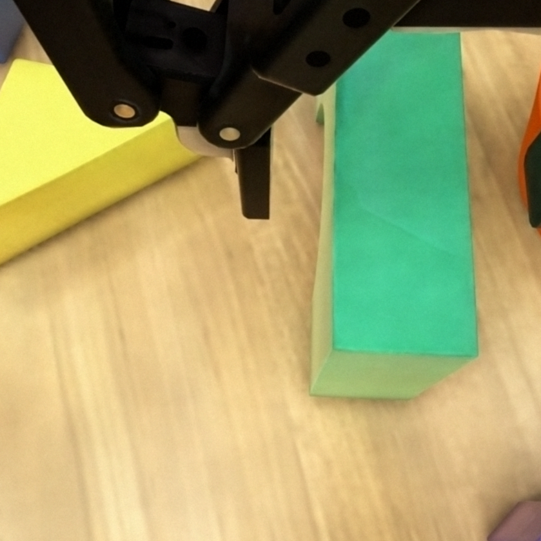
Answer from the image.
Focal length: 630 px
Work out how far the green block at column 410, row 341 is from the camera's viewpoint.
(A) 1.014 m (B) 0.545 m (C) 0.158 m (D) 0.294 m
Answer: C
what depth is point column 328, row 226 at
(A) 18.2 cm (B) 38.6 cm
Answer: A
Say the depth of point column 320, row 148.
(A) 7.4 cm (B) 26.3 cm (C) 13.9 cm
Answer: B
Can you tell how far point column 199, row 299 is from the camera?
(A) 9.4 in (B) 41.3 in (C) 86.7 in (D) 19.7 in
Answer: A
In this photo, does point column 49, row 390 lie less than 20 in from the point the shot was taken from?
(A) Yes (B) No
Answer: A
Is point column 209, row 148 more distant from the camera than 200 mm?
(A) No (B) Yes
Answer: A
